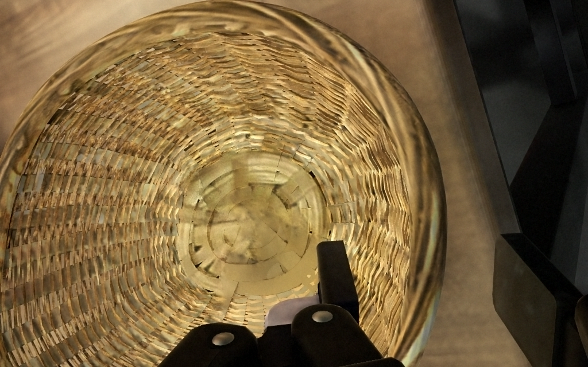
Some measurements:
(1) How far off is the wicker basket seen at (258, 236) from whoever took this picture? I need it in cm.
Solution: 27
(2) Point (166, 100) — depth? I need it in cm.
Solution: 25
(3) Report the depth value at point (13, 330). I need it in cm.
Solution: 28
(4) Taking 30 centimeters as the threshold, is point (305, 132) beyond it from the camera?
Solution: No
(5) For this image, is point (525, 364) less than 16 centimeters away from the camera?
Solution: No
